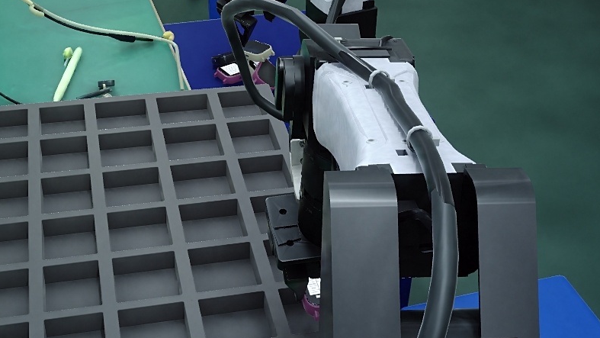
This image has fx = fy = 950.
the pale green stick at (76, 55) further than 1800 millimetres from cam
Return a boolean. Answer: False
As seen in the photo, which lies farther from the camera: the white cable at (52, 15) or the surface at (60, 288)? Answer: The white cable at (52, 15).
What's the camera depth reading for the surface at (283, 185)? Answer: About 1023 millimetres.
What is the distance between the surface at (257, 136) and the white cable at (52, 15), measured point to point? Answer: About 380 millimetres.
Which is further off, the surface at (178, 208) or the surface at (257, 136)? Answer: The surface at (257, 136).
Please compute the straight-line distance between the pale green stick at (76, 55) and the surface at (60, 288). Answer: About 522 millimetres.
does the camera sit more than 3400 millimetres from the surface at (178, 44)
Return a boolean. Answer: False
